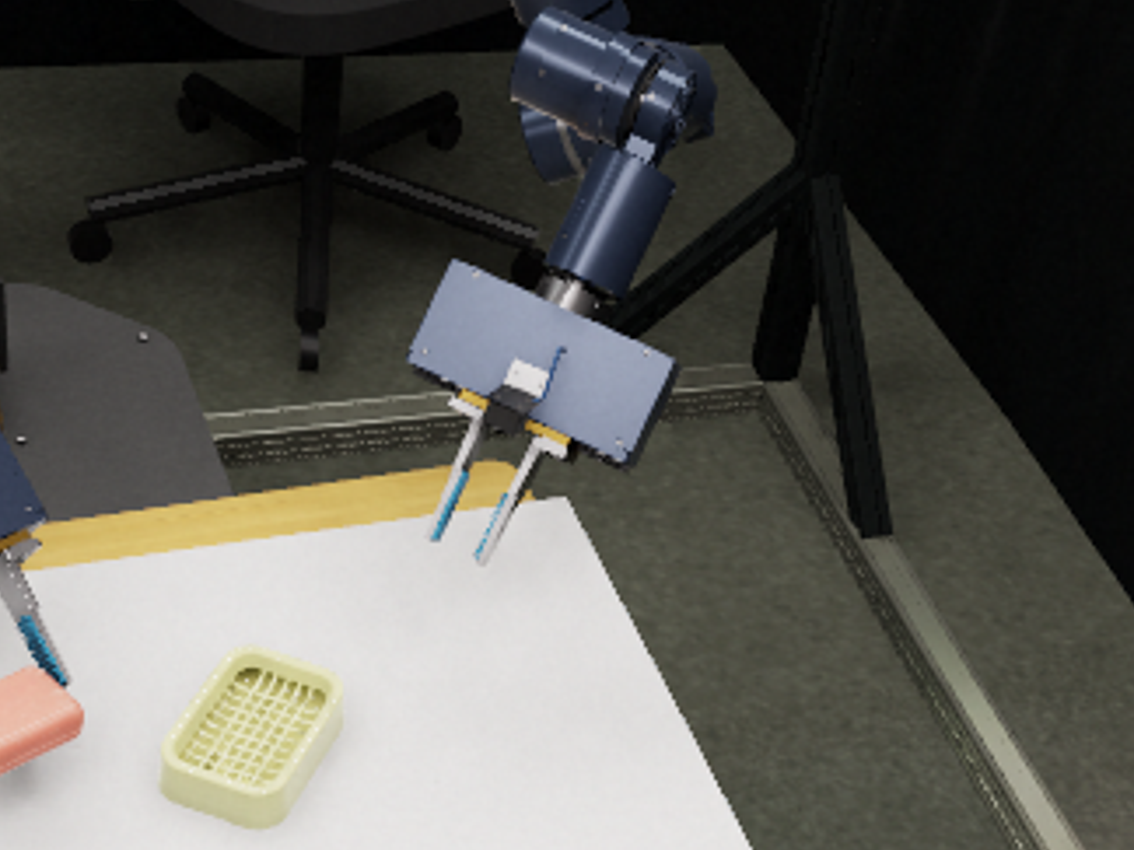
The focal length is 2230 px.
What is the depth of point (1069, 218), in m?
2.781
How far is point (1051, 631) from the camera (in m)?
2.641
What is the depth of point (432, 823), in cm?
143.0
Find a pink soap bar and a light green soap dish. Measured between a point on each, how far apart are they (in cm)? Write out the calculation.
Pink soap bar: at (8, 704), depth ≈ 135.0 cm
Light green soap dish: at (257, 806), depth ≈ 139.5 cm
Difference across the image ≈ 15.9 cm
Depth difference = 139.5 − 135.0 = 4.5 cm
Straight-line distance = √(difference across the image² + depth difference²) = √(15.9² + 4.5²) = 16.5 cm
